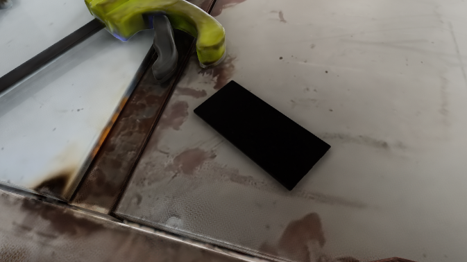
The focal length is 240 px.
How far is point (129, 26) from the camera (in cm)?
26.1
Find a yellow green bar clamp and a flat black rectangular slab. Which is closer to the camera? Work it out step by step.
Yellow green bar clamp: at (116, 16), depth ≈ 25.7 cm
Flat black rectangular slab: at (285, 143), depth ≈ 19.6 cm
Comparison: 19.6 < 25.7
Closer to the camera: flat black rectangular slab
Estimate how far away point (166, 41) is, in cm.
24.5
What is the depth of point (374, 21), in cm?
27.2
